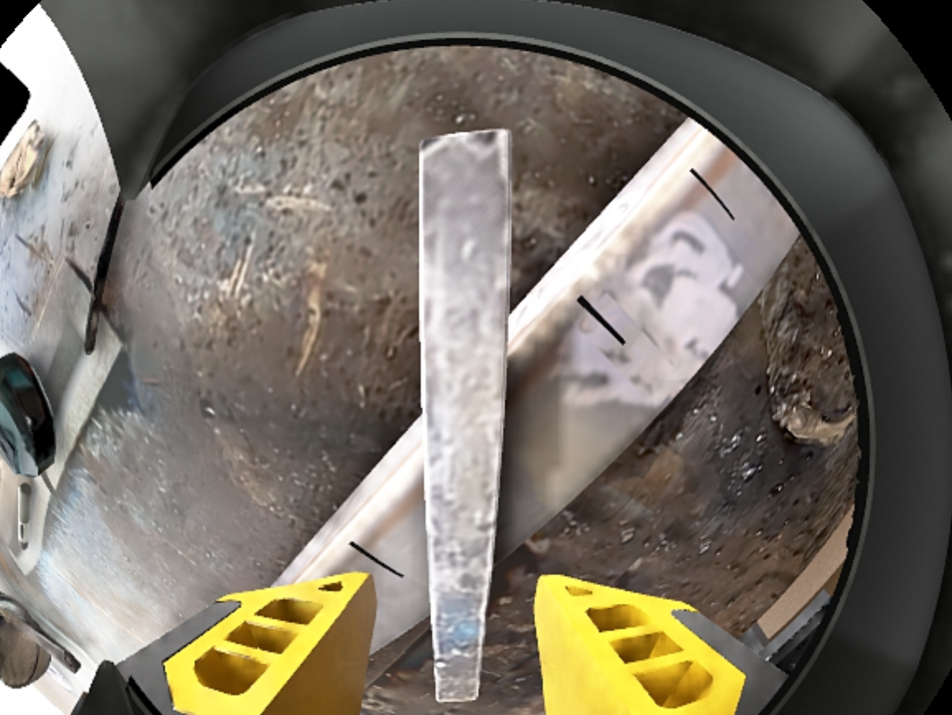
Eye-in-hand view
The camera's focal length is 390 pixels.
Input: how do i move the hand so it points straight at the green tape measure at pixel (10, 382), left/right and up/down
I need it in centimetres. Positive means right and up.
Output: [-28.0, +4.1]
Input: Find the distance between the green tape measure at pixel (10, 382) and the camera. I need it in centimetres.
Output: 13.3
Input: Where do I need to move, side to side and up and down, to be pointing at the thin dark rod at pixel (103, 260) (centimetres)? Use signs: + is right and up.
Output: [-17.4, +9.8]
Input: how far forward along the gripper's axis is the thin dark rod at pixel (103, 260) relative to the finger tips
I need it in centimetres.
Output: 7.0
